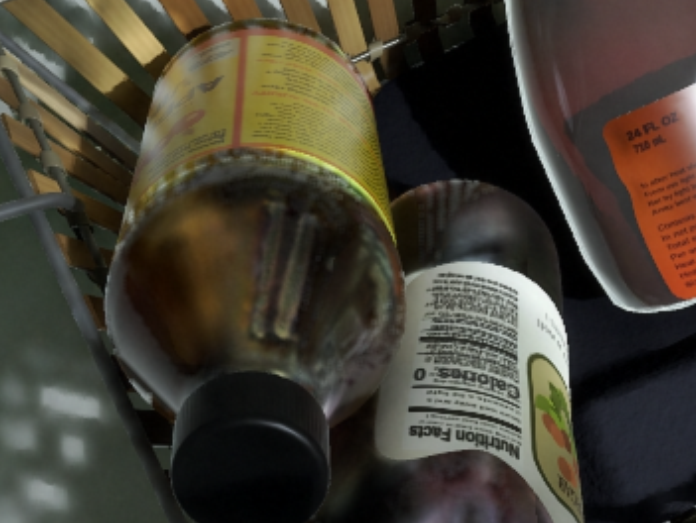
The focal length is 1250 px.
**Question:** Please report the distance between the lens and the spot at <459, 329>. No need to be exact.
**Answer:** 31 centimetres

**Question:** How far away from the viewer does the spot at <117, 484> sit? No need to be exact.
**Answer:** 38 centimetres

**Question:** Estimate the camera's range to the spot at <441, 60>. No need to be exact.
**Answer:** 43 centimetres

**Question:** Is the spot at <651, 369> further back in the scene than the spot at <159, 32>?
**Answer:** no

**Question:** How far into the scene is the spot at <407, 512>, counting from the camera? No need to be exact.
**Answer:** 26 centimetres

